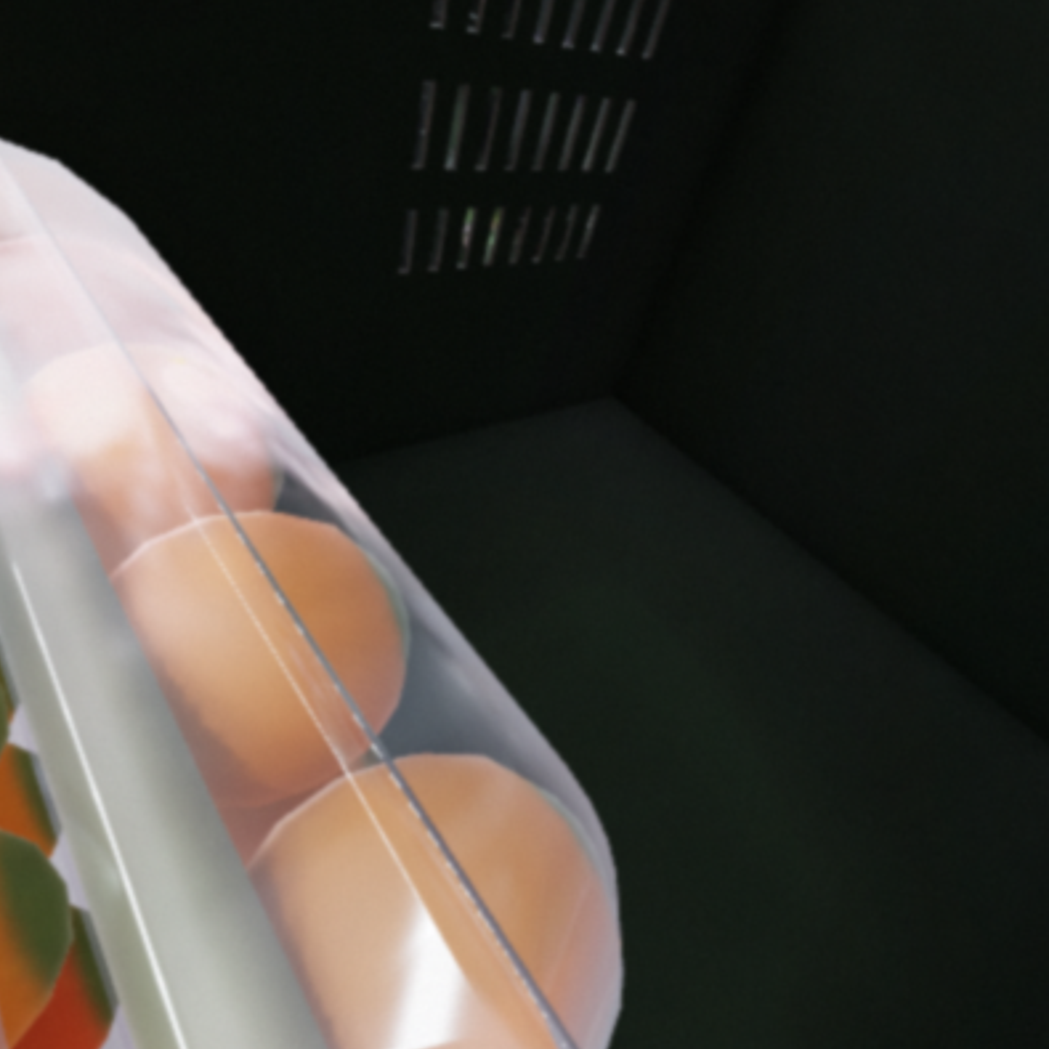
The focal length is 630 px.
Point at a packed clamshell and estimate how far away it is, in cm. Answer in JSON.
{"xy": [250, 758], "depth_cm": 6.1}
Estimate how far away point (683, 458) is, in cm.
37.5
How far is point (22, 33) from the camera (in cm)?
14.9
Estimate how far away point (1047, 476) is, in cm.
24.9
